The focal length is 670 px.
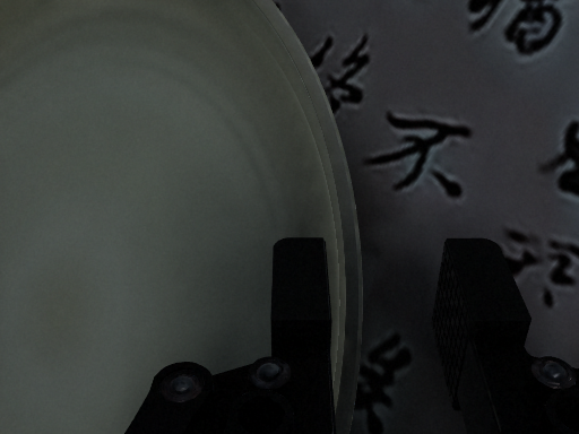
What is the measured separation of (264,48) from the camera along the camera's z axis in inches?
5.69

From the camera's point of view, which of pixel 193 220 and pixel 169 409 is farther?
pixel 193 220

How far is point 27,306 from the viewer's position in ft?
0.624

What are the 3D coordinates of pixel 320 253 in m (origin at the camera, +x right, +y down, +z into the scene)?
(0.005, 0.005, 0.098)

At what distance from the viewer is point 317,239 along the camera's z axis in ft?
0.330

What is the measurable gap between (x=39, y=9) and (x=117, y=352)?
10.3 cm

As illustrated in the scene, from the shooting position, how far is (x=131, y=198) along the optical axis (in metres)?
0.176

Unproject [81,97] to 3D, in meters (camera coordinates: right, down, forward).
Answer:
(-0.060, -0.035, 0.194)

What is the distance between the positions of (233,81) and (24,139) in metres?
0.081

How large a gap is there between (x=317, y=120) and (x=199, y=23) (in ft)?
0.181

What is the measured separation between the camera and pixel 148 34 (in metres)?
0.180

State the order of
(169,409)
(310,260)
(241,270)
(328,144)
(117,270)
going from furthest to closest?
(117,270) > (241,270) > (328,144) > (310,260) > (169,409)

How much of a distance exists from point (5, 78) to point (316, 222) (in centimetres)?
12.6

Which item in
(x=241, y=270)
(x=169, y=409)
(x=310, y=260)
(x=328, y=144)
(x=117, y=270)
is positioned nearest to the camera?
(x=169, y=409)

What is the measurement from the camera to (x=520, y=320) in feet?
0.283

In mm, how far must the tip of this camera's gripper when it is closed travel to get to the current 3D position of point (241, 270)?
56

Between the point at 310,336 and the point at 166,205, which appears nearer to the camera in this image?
the point at 310,336

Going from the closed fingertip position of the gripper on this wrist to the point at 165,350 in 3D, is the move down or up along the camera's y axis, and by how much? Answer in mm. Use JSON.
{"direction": "down", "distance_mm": 21}

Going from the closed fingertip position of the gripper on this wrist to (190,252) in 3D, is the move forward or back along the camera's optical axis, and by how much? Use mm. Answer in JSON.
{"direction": "forward", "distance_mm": 59}

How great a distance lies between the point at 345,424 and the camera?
0.358ft

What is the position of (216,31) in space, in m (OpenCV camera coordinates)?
(-0.018, -0.045, 0.162)

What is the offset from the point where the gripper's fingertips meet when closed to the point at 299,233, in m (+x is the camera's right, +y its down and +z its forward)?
(-0.012, -0.008, 0.041)

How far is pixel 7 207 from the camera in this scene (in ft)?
0.666

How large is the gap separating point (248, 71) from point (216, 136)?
0.060ft

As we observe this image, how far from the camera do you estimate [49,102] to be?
201mm

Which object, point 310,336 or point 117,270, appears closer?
point 310,336

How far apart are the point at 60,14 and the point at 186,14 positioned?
0.049 metres
